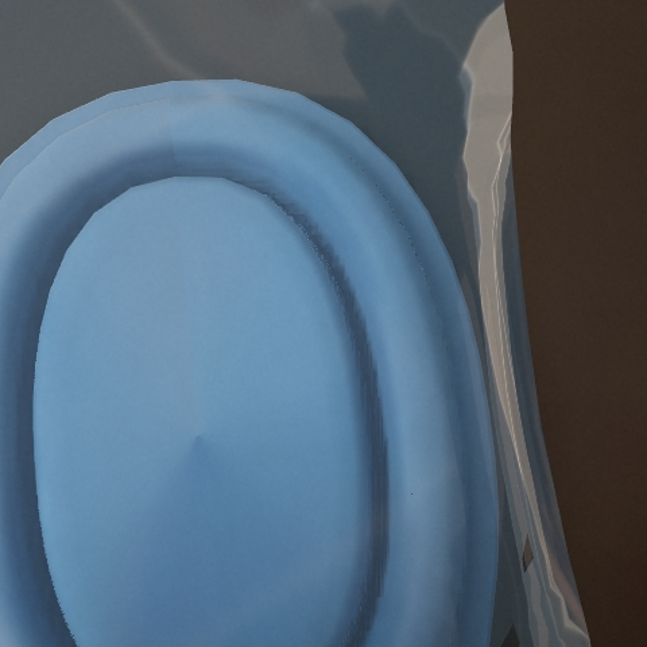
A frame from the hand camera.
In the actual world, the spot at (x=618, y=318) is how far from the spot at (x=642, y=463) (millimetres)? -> ~26 mm
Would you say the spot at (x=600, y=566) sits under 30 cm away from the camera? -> yes
